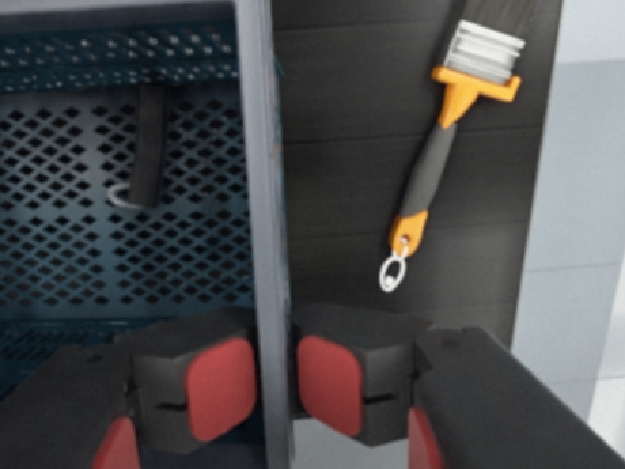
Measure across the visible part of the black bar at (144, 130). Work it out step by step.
Real size ≈ 8.4 cm
Edge pixels: (131, 209), (152, 85)
Apparent size = sqrt((152 - 131)^2 + (209 - 85)^2) = 126 px
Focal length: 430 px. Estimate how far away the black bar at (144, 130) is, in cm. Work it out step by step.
Depth = focal length * real size / apparent size = 430 * 8.4 / 126 = 28.7 cm
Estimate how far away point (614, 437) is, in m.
1.423
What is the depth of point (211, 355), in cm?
15.2
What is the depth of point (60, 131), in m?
0.298
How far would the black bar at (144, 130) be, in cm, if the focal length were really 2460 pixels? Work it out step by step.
Depth = focal length * real size / apparent size = 2460 * 8.4 / 126 = 164.0 cm
